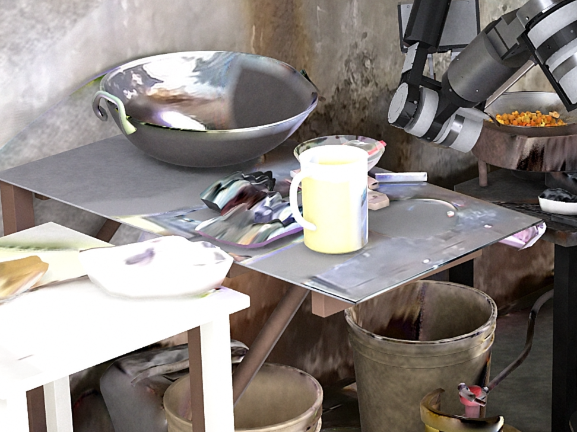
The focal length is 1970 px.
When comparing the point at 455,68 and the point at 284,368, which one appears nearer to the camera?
the point at 455,68

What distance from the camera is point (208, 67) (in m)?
3.91

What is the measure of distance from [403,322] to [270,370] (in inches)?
20.22

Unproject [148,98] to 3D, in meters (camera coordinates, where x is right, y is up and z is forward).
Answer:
(-0.273, 0.231, 3.849)

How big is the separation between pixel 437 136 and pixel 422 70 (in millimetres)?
113

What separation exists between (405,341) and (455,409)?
19.5cm

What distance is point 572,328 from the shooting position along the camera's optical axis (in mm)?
4113

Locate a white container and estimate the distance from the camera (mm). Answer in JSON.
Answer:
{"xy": [180, 265], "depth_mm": 3230}

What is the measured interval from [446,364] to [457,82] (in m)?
0.90

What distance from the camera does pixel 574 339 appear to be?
13.539ft

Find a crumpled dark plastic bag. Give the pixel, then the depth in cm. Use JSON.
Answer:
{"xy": [250, 197], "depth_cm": 343.8}

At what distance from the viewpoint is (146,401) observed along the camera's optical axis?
3.83 meters

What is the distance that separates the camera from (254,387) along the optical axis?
379.3 cm

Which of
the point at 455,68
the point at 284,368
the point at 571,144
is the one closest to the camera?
the point at 455,68

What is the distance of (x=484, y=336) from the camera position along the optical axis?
156.08 inches

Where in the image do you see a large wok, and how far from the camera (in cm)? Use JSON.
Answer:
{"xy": [208, 121], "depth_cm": 386.2}

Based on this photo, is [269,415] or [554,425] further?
[554,425]

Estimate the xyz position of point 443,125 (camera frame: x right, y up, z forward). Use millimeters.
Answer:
(260, 152, 3307)

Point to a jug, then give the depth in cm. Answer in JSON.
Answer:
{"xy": [338, 227], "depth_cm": 327.5}

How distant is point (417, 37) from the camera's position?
3.32 meters

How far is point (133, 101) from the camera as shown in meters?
3.82
